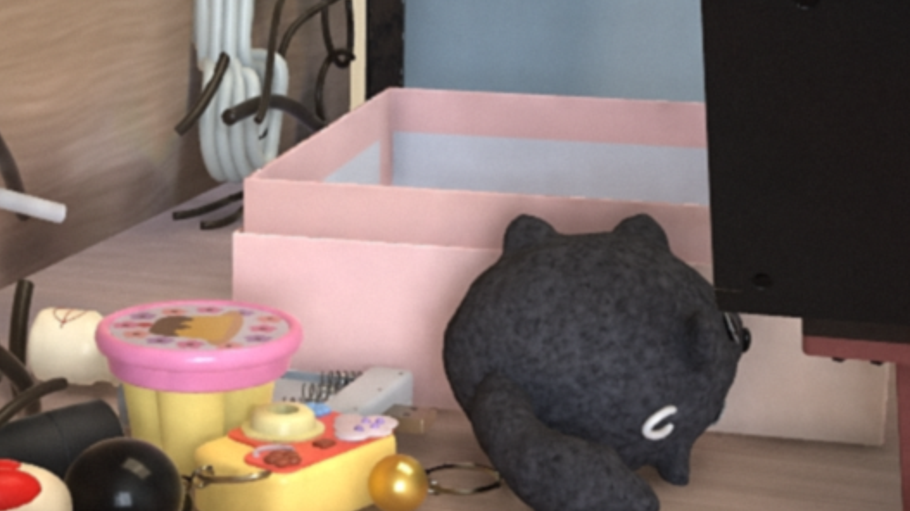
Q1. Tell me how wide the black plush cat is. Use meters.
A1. 0.075 m

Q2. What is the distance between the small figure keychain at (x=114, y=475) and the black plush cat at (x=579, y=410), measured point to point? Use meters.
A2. 0.129 m

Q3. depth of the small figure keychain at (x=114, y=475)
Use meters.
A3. 0.508 m

